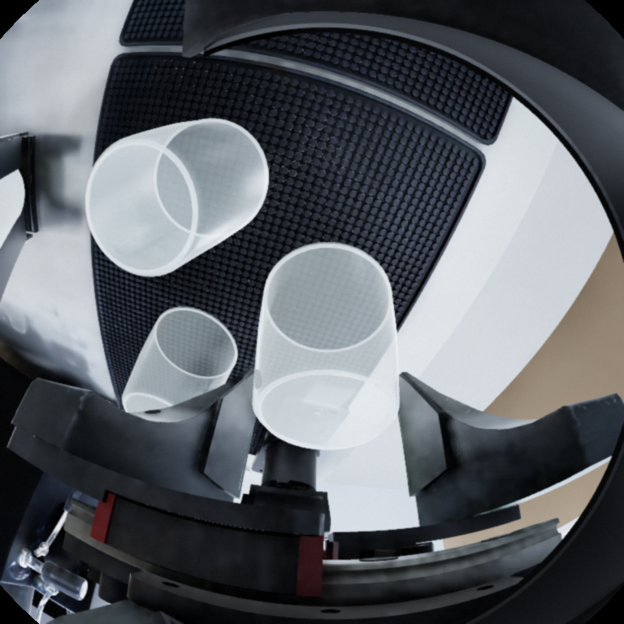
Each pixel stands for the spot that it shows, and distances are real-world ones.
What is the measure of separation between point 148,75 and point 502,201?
293 mm

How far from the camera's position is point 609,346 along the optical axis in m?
0.828

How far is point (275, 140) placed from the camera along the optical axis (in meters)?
0.166

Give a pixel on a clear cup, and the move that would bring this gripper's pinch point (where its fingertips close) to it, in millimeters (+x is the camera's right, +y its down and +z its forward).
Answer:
(303, 325), offset (-12, -24, -21)

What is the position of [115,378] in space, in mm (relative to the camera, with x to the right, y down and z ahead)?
(-258, 87, 307)

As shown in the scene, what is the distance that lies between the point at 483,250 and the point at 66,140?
15.24 inches

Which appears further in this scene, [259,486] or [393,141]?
[259,486]

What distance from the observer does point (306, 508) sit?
221 mm

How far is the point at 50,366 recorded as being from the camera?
12.76 inches

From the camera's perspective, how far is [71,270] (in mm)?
230

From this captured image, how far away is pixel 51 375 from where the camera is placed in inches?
13.29

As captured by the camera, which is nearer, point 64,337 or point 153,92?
point 153,92

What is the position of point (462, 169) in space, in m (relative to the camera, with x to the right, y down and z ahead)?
(0.109, -0.103, 0.168)

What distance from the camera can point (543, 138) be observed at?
0.149m

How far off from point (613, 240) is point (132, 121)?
6.190 ft

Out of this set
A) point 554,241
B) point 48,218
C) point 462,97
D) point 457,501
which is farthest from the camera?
point 554,241

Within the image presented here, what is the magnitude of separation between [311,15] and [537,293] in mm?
1566

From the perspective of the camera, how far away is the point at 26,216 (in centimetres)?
18.5
